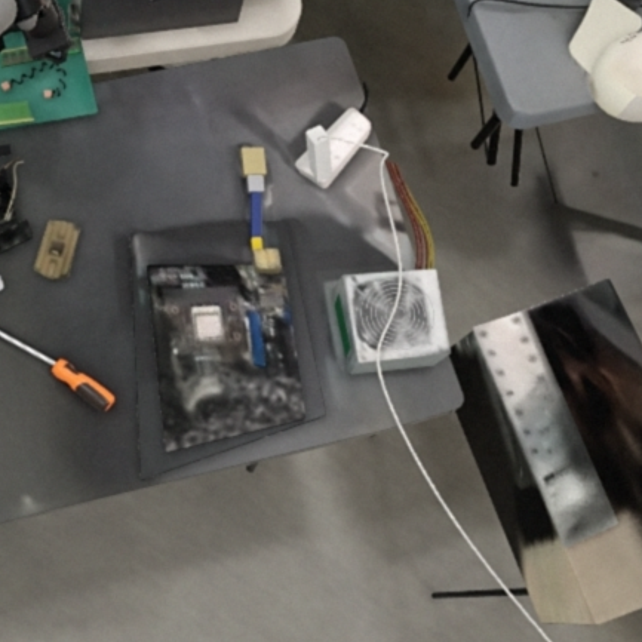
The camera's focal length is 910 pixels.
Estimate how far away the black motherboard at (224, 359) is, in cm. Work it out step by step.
Actual size: about 29.1 cm
Edge pixels: (211, 265), (235, 435)
Apparent size = sqrt((235 - 211)^2 + (435 - 265)^2) = 172 px
Depth = focal length * actual size / apparent size = 910 * 29.1 / 172 = 154.0 cm
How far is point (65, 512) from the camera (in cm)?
217.3
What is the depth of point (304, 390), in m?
1.512
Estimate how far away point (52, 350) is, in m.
1.488
